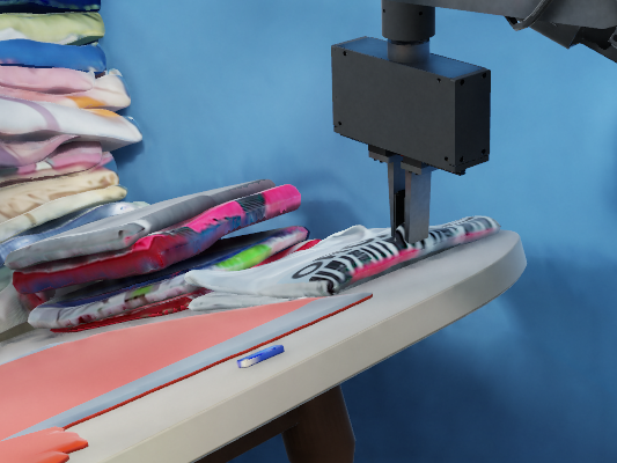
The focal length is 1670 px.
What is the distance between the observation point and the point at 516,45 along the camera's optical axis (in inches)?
66.68

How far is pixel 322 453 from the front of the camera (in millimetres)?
1489

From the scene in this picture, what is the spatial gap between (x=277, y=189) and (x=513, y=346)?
0.999 feet

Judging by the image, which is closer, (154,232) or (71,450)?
(71,450)

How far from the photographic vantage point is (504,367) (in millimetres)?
1792

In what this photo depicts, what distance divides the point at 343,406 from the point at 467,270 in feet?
0.673

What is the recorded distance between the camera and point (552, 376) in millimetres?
1759

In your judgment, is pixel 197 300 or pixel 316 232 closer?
pixel 197 300

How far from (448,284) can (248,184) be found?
53.2 cm

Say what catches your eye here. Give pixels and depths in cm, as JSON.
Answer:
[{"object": "folded white shirt", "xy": [386, 254], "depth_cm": 149.6}, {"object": "folded red shirt", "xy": [145, 252], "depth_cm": 165.7}, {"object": "folded patterned shirt", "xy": [95, 311], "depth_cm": 171.8}, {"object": "folded grey shirt", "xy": [160, 212], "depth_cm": 169.9}]

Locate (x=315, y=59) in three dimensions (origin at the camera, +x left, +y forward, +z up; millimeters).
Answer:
(-8, 1846, 190)

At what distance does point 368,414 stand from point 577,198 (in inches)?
15.26

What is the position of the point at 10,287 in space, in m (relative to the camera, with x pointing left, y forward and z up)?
(0.325, 1.819, -0.061)

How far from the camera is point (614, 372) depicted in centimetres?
171.4

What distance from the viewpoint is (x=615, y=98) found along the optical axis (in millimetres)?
1643

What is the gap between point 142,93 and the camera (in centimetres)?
200.8

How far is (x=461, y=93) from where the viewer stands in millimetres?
1404

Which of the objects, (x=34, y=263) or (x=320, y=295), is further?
(x=34, y=263)
